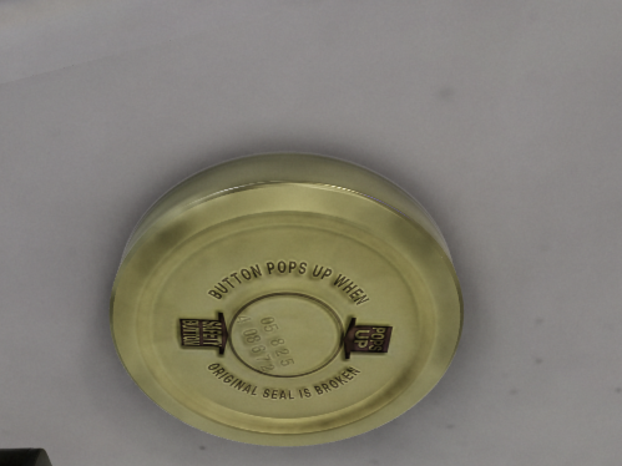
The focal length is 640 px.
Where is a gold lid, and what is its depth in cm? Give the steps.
Pixel: (259, 285)
Edge pixels: (109, 298), (462, 298)
Span in pixels = 462 - 109 = 353 px
Actual span ≈ 6.2 cm
Distance from the camera = focal length × actual span / span in pixels = 640 × 6.2 / 353 = 11.2 cm
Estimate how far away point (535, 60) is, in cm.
9.8
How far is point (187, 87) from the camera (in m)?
0.10
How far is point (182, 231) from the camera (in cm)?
10.3
